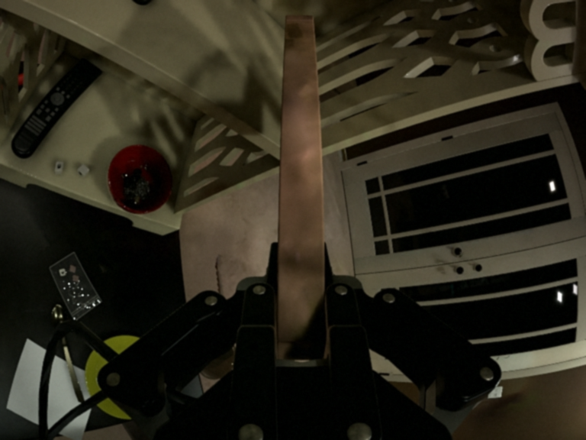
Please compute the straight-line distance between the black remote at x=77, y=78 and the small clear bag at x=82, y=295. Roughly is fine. 41 cm
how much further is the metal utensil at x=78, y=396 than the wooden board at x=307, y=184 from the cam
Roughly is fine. 18 cm
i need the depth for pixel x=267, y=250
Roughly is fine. 144 cm
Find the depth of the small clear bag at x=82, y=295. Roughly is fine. 36 cm
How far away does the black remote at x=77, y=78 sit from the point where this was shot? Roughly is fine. 31 cm
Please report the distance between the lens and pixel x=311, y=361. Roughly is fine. 7 cm
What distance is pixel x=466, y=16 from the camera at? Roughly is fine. 18 cm
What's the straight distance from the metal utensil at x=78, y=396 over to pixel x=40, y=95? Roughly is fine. 57 cm
